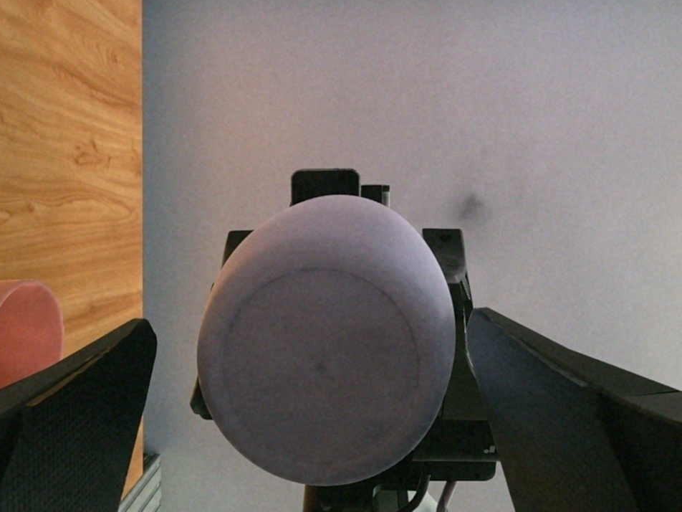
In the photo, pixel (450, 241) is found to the right of the gripper.
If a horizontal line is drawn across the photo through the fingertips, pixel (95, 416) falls below it.
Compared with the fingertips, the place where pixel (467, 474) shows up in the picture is lower.
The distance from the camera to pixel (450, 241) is 28cm.
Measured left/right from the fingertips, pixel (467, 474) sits 10cm right.
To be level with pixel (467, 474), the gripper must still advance 4cm.
